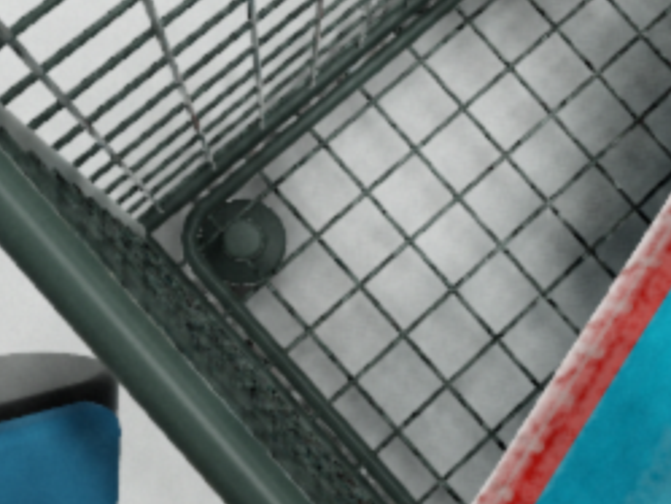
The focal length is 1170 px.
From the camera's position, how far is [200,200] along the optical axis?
0.747ft

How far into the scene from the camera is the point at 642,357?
0.600 ft

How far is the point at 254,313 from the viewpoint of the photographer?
9.29 inches

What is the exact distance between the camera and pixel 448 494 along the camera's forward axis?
0.235 m

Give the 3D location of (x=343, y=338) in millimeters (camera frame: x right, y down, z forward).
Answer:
(2, 17, 236)

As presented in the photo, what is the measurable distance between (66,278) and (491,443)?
17.7 centimetres

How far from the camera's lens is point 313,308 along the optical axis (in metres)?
0.237

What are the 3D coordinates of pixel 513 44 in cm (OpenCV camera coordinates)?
(3.8, -4.4, 24.3)

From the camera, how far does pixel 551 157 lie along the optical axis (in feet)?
0.791

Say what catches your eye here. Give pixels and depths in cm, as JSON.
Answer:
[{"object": "black wire basket", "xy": [168, 370], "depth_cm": 6.9}]

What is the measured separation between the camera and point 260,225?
0.755 ft

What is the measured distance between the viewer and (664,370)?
0.588 feet
